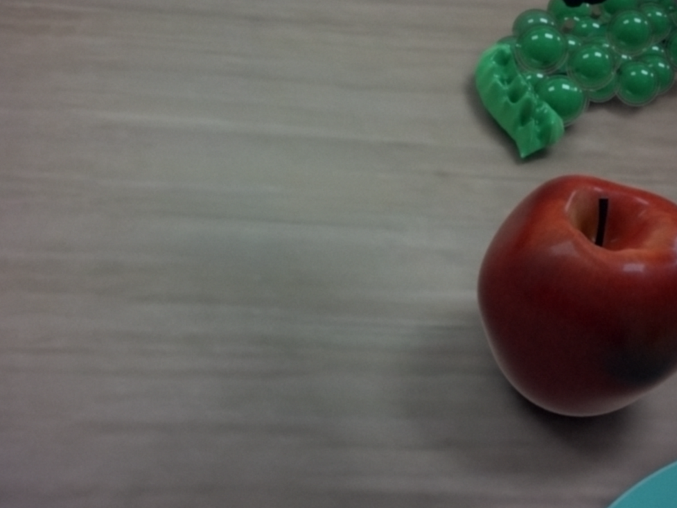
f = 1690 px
What depth does the camera see the red apple near <617, 292> at in cm? 50.4
How far is the spot at <232, 127> beyond the spot at <204, 409> as seen from the camera in cm? 10.6
Say how far the spot at <204, 409> is from the red apple near <617, 292>. In cm, please. 13.3
What's farther from the viewpoint: the spot at <532, 368> or the spot at <533, 132>? spot at <533, 132>
For this image, determine the depth of the spot at <400, 326>. In cm, please. 57.3
